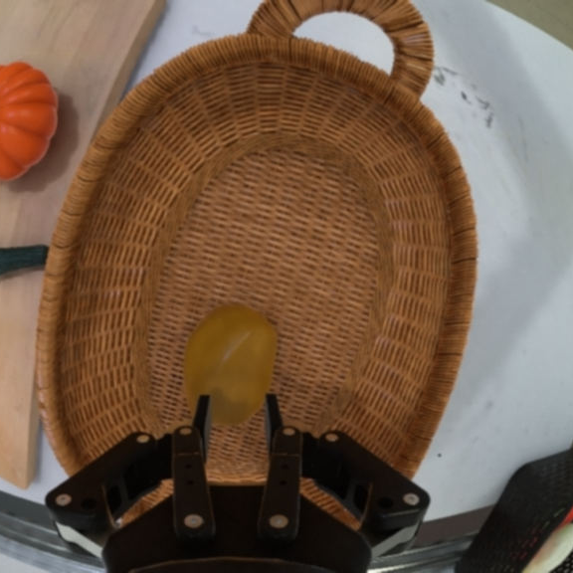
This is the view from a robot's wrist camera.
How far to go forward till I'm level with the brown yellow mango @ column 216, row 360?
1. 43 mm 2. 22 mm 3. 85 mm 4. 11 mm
2

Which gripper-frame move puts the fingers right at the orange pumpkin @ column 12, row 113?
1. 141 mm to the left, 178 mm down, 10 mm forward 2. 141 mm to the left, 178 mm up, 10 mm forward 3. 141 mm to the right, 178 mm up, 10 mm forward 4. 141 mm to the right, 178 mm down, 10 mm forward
2

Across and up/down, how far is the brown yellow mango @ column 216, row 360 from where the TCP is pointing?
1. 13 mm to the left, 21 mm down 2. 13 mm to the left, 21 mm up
2

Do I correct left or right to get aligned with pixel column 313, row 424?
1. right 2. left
1

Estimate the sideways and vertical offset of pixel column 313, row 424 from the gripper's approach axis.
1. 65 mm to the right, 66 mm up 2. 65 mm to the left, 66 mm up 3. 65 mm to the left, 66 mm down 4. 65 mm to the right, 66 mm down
4

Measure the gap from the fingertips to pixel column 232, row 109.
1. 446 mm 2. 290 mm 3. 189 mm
3

